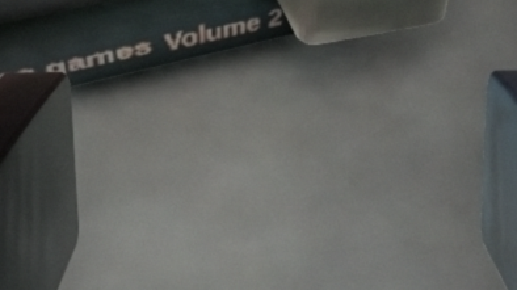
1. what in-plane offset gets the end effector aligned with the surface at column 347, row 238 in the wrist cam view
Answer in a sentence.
The in-plane displacement between the gripper axis and the surface at column 347, row 238 amounts to 1.3cm to the right and 3.8cm down.
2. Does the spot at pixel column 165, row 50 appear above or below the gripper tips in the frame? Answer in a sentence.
The spot at pixel column 165, row 50 appears above the gripper tips in the frame.
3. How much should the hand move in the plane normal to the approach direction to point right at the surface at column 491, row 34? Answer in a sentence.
The in-plane displacement from the gripper axis to the surface at column 491, row 34 amounts to 5.2cm to the right and 1.3cm down.
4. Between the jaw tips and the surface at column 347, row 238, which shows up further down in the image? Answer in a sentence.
In the image, the surface at column 347, row 238 appears further down.
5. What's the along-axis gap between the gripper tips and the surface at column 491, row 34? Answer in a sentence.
The approach depth from the fingertips to the surface at column 491, row 34 is about 10.5cm.
